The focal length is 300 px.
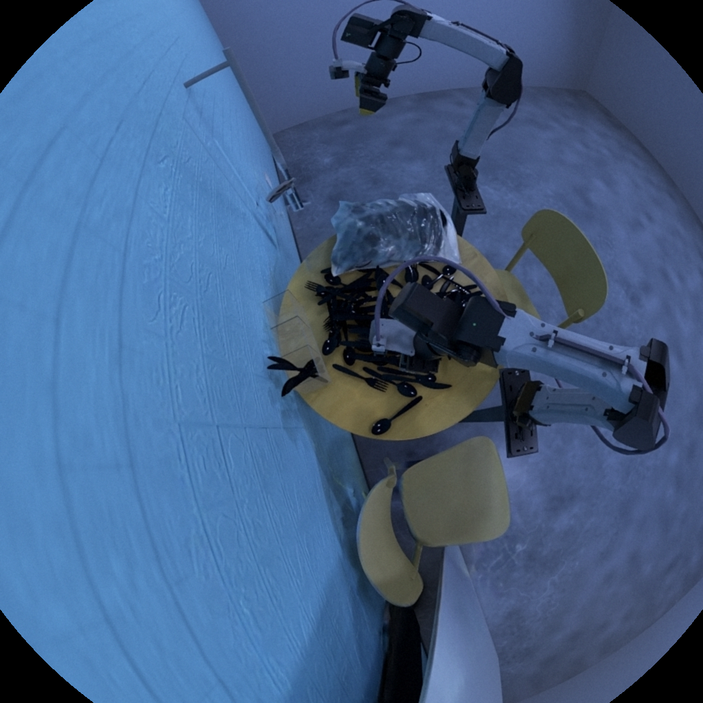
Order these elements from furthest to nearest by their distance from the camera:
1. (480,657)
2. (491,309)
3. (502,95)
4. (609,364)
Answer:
(480,657), (502,95), (491,309), (609,364)

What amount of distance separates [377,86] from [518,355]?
0.594 metres

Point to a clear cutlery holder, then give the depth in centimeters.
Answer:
(287, 318), 76.8 centimeters

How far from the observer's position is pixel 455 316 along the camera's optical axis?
391 millimetres

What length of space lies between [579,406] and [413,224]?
1.868 feet

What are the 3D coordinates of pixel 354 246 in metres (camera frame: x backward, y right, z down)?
(-0.730, 0.008, -0.265)

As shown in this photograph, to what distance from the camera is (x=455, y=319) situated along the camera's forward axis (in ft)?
1.281

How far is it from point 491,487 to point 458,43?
1.168 metres

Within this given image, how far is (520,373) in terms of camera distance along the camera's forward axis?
0.621 metres

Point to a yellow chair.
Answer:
(465,484)

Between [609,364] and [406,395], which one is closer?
[609,364]

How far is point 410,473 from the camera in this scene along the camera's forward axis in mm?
876

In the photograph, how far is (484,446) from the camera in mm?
848

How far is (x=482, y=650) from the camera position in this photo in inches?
26.48

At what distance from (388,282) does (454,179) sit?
0.606 m

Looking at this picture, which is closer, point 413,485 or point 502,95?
point 502,95

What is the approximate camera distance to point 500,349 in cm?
31.1

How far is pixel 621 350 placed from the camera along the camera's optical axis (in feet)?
0.742

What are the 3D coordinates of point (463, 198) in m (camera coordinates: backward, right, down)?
(-0.765, 0.331, -0.450)
